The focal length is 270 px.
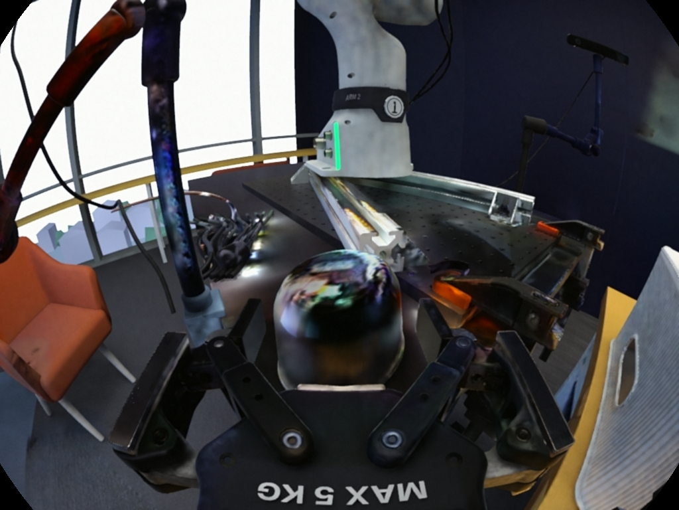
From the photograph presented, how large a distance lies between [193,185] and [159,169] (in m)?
0.689

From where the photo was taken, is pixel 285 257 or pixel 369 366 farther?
pixel 285 257

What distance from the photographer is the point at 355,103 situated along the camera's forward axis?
1.183 feet

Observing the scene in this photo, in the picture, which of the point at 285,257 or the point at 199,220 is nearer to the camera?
the point at 285,257

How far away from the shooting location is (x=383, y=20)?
13.47 inches

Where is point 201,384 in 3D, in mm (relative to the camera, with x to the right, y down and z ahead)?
(-59, 55, 99)

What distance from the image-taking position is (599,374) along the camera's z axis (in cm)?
21.0

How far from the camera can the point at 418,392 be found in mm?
74

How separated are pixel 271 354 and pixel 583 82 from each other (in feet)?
6.603

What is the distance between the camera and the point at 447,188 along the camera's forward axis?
43.0cm

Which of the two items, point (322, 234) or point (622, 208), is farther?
point (622, 208)

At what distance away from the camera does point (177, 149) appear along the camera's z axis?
14.7 centimetres

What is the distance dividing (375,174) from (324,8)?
0.914 ft

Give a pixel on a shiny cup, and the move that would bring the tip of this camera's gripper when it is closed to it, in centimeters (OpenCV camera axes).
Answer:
(334, 295), offset (-0.3, -1.1, -4.1)

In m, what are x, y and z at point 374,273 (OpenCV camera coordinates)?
(0.018, 0.009, 0.136)

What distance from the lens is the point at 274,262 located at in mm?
278

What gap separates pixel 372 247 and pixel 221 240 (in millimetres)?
188

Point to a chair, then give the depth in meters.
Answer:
(39, 321), 0.663 meters

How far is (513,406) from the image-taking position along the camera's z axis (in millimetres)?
78
